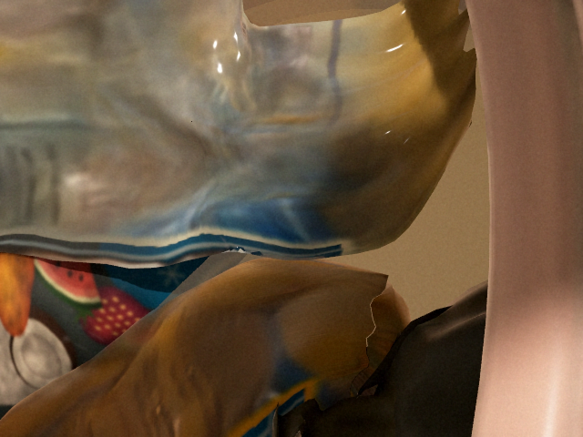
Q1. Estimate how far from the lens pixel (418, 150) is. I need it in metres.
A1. It's 0.394 metres away.

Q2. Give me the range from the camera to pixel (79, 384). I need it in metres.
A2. 0.453 metres or so.

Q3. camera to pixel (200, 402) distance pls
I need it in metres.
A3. I'd say 0.398 metres.

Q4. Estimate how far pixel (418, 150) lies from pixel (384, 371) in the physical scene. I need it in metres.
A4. approx 0.058 metres

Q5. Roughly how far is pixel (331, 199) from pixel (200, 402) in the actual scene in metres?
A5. Roughly 0.062 metres.

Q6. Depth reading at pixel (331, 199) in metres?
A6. Roughly 0.398 metres.

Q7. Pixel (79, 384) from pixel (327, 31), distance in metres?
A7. roughly 0.129 metres

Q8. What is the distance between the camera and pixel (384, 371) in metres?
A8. Close to 0.383 metres.

